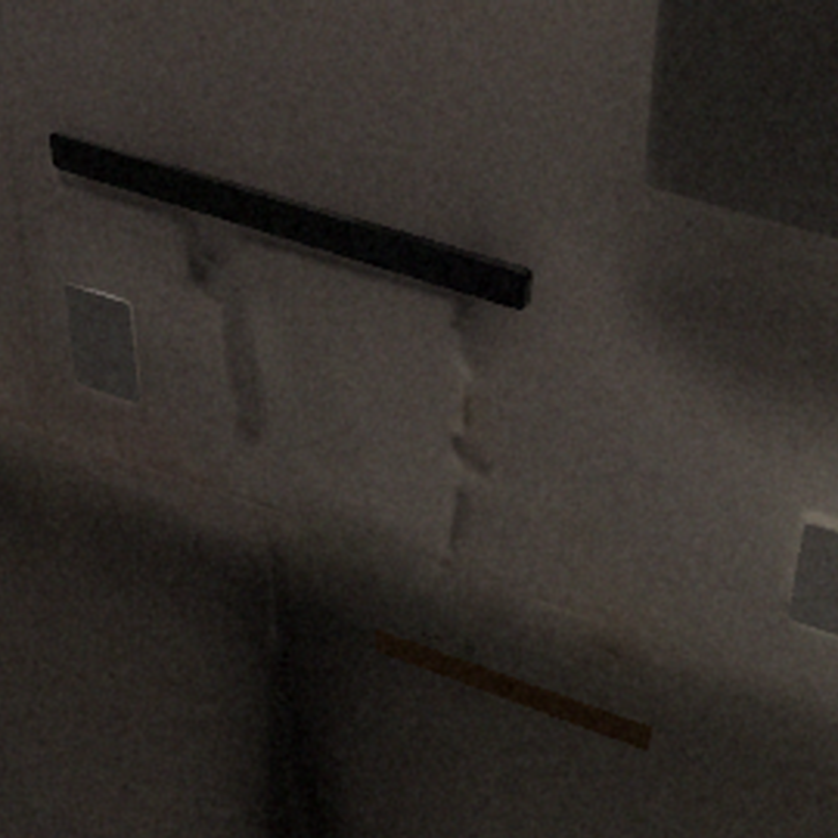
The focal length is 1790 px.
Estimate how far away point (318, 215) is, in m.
1.648
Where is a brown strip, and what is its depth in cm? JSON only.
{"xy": [588, 712], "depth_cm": 184.6}
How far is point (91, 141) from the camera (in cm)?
172.2
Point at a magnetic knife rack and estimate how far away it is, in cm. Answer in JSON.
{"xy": [262, 212], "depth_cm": 167.4}
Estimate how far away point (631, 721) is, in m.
1.835
